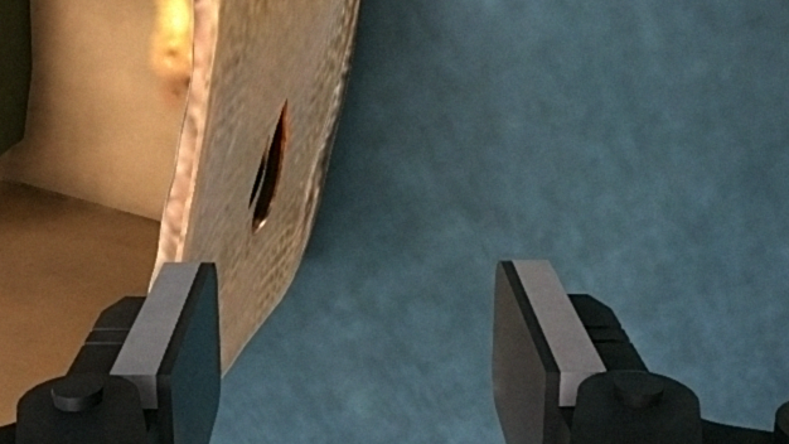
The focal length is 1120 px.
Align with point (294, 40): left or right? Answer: Left
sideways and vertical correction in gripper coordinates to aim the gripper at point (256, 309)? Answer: 29 mm left; 69 mm down
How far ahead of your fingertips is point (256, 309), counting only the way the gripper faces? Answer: Approximately 169 mm
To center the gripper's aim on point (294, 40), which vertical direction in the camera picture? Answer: Up
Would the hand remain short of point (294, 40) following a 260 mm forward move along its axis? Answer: No
